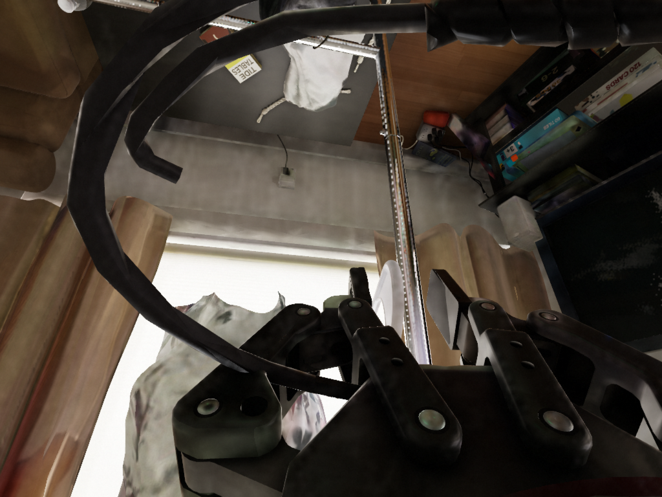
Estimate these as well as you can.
Prompt: Say whether point (395, 235) sits closer to the lens than the clothes rack near (414, 342) does. Yes or no?
Response: No

Prompt: Give the depth of point (415, 335) relative to the camera. (Unit: mm)
Response: 363

Prompt: Need depth of point (549, 349) from the camera. (Unit: mm)
Response: 115

Prompt: Out of point (543, 173) and point (319, 39), which is closer in?
Response: point (319, 39)

Prompt: Estimate the distance from the camera to point (255, 27). (Unit: mm)
Response: 73

Prompt: How far from the camera would you say point (209, 459) is, in mm?
Response: 73

